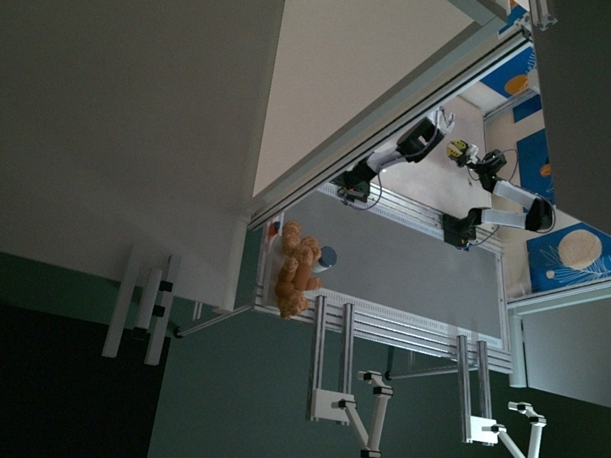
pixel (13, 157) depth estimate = 1.3 metres.
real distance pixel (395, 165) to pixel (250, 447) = 1.4 metres.
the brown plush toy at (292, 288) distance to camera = 1.5 metres.
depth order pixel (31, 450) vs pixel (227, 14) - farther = Pixel (227, 14).
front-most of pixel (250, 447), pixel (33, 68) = Pixel (33, 68).
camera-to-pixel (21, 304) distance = 1.9 metres.
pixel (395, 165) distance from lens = 2.1 metres.
